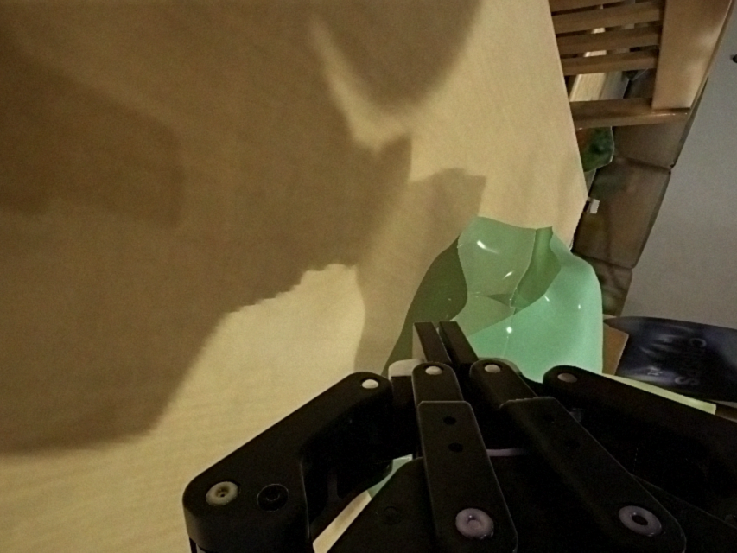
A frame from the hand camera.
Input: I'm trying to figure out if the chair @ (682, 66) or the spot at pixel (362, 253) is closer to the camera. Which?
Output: Comparing how far the chair @ (682, 66) and the spot at pixel (362, 253) are from the camera, the nearer is the spot at pixel (362, 253).
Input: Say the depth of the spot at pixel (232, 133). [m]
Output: The spot at pixel (232, 133) appears at a camera distance of 0.149 meters.
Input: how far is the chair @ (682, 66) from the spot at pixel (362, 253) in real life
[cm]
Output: The distance of the spot at pixel (362, 253) from the chair @ (682, 66) is about 61.6 centimeters.
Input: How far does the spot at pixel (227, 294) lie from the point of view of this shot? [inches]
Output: In this image, the depth of the spot at pixel (227, 294) is roughly 6.6 inches.
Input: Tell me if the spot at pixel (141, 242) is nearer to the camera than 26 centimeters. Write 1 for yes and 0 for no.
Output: 1
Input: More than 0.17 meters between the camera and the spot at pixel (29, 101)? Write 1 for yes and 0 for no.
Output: 0
